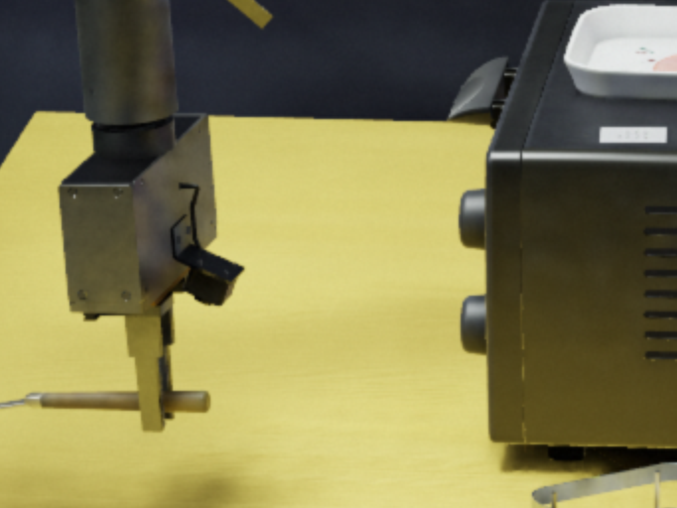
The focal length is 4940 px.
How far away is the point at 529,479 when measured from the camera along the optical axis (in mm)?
2863

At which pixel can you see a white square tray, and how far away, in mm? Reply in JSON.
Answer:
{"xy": [628, 40], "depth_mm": 3025}

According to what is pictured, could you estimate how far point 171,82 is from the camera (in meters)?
2.731

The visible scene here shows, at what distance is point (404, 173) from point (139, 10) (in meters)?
0.767

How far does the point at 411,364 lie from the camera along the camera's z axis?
3060 millimetres

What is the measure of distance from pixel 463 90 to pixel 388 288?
0.699 feet

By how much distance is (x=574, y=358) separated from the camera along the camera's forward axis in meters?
2.840

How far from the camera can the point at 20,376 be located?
3.044 metres

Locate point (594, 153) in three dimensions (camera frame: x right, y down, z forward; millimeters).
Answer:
(145, -57, 2810)

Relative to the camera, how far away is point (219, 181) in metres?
3.437

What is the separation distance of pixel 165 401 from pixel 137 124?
0.166m

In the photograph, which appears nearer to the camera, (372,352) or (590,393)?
(590,393)

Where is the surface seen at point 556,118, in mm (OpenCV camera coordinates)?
(127, -79, 2872)

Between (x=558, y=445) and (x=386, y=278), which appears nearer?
(x=558, y=445)

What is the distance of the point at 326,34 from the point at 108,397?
1.329 meters

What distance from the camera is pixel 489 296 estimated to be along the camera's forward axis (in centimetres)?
283.5

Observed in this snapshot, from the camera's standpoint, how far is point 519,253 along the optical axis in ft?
9.267

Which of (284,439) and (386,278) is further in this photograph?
(386,278)
